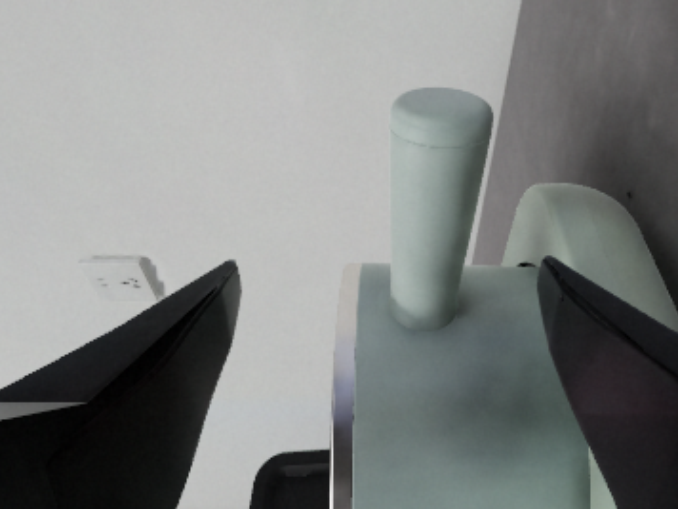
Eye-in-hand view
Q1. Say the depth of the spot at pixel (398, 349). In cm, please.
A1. About 19.0cm

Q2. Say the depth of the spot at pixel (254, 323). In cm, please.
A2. About 84.4cm

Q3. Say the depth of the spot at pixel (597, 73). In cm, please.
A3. About 29.2cm

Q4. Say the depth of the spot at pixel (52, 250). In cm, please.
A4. About 74.8cm

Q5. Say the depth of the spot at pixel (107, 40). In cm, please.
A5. About 52.4cm

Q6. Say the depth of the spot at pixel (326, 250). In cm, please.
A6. About 71.5cm

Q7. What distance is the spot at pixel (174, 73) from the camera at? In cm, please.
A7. About 54.3cm

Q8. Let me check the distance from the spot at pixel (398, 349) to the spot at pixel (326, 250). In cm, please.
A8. About 52.7cm

